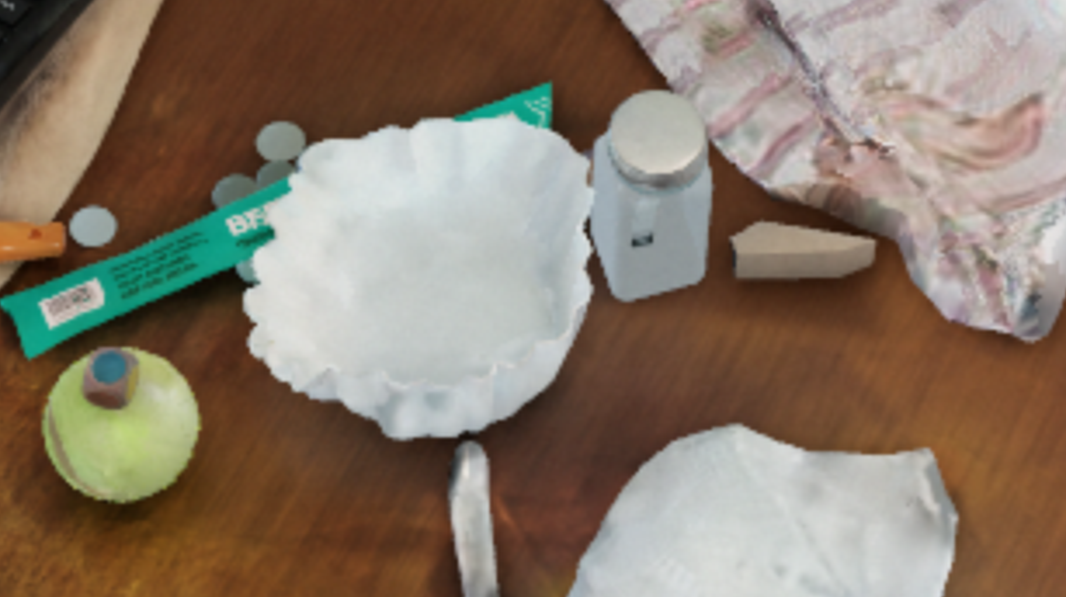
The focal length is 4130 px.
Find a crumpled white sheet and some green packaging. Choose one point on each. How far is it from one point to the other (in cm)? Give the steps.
Crumpled white sheet: pixel (776, 581), depth ≈ 175.7 cm
Green packaging: pixel (189, 248), depth ≈ 180.8 cm
Gap across the image ≈ 29.5 cm
Depth gap = 180.8 − 175.7 = 5.1 cm
Total distance = √(gap across the image² + depth gap²) = √(29.5² + 5.1²) = 29.9 cm
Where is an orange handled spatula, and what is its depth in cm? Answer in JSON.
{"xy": [29, 234], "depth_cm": 180.3}
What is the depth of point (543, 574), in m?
1.762
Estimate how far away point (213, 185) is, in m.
1.846
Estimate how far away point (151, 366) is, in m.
1.731
